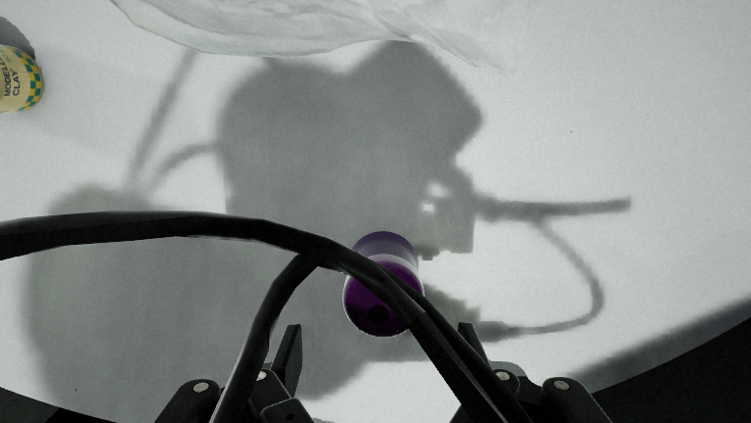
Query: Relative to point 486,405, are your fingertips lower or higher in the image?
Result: Higher
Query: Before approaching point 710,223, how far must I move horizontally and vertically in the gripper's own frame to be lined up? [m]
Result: 0.212 m right; 0.030 m up
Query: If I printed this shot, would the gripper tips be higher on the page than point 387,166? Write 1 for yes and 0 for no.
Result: 0
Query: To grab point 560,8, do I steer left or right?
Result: Right
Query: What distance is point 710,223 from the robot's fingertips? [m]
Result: About 0.230 m
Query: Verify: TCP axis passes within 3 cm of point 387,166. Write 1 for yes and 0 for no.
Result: 0
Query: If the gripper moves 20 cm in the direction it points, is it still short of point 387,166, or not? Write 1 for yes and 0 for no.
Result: 0
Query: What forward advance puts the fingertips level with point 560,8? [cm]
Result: About 8.3 cm
